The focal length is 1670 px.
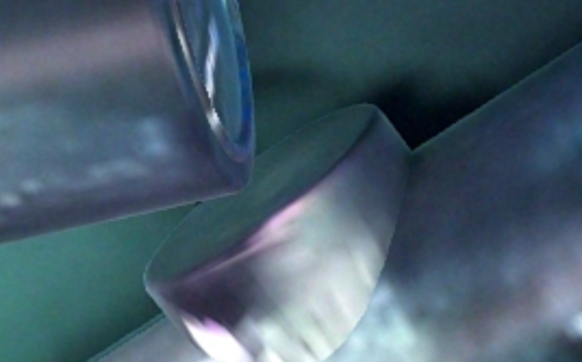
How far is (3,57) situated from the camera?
0.179 m

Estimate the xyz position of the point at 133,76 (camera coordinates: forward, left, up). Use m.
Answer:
(0.178, 0.017, 0.011)

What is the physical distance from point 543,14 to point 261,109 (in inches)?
1.67

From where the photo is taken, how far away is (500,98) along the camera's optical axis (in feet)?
0.712

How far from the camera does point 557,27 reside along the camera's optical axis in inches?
9.18

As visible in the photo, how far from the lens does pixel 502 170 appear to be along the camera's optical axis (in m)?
0.205

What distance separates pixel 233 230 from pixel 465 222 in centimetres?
3.0

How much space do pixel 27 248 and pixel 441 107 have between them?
6.6cm

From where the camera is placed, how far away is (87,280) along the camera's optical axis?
255mm

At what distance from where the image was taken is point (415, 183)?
0.700ft

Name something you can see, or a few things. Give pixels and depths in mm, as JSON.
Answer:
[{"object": "dark cylinder", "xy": [376, 321], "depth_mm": 207}]

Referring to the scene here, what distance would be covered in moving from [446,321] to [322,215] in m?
0.020

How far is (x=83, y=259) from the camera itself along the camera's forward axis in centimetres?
25.3

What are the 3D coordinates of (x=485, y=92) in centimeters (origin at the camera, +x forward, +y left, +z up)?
(23.8, -2.8, 1.3)

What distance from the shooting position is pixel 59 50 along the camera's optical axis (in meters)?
0.178
